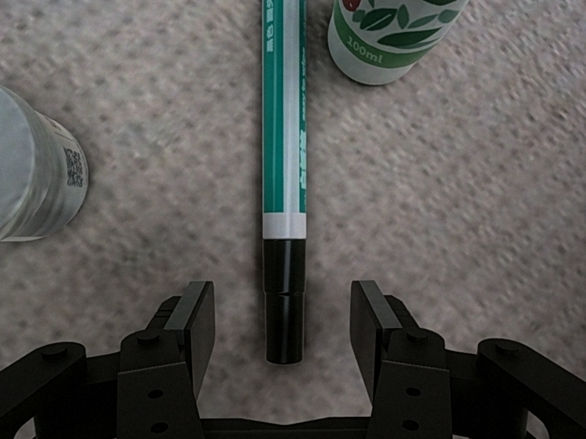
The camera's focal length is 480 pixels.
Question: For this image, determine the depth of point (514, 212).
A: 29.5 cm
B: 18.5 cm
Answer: B

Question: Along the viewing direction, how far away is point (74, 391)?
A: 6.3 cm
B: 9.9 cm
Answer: B

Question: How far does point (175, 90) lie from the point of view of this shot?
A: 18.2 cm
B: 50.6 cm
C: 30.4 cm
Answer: A

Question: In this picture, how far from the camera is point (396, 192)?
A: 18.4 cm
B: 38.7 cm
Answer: A

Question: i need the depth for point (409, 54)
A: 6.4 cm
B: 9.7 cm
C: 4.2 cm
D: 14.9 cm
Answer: D

